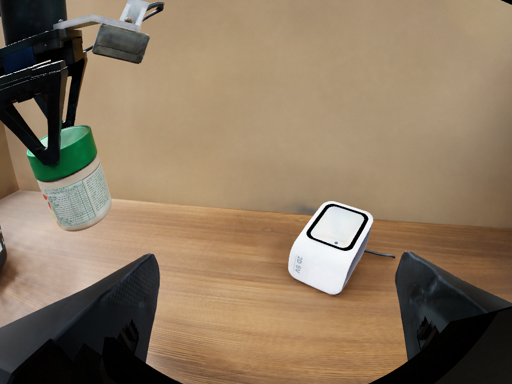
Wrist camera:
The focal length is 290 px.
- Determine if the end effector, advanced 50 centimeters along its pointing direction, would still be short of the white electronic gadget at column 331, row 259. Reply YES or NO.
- NO
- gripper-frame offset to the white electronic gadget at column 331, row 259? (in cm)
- 7.8 centimeters right, then 17.7 centimeters down, then 21.1 centimeters forward
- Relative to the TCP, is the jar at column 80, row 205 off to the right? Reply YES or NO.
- NO
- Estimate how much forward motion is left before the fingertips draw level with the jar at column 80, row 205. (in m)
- 0.107 meters
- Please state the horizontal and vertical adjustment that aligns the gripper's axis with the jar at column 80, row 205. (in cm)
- 17.4 centimeters left, then 3.7 centimeters down
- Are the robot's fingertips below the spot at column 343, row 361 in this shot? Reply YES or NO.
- NO
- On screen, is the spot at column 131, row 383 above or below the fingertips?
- below
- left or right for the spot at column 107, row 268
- left
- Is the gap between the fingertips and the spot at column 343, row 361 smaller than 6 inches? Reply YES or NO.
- NO
